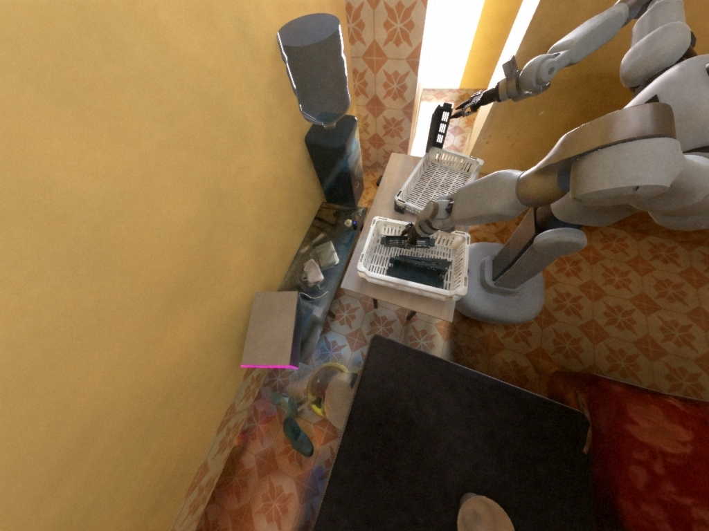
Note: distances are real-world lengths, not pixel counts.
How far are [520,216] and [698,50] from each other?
1068 millimetres

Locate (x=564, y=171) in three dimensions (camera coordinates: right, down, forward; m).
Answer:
(0.349, -0.157, 0.341)

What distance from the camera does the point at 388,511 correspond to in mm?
702

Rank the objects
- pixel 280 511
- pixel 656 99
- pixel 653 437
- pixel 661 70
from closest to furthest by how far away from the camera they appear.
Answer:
pixel 656 99 → pixel 661 70 → pixel 653 437 → pixel 280 511

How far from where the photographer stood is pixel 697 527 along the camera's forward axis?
643 mm

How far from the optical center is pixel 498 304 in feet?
4.291

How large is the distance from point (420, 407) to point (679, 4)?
1.421 meters

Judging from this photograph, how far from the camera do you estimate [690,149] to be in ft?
1.367

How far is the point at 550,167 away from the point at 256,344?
3.857 feet

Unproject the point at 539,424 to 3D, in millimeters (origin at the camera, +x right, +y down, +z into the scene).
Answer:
(670, 575, 742)

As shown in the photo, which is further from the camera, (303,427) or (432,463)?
(303,427)

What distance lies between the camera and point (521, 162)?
4.855 feet

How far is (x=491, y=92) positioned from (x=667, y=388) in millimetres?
2040

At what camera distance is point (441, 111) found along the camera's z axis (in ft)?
3.176

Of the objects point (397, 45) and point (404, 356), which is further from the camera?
point (397, 45)

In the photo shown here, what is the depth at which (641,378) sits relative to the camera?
1.291 m

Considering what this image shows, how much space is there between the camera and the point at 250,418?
1.462m
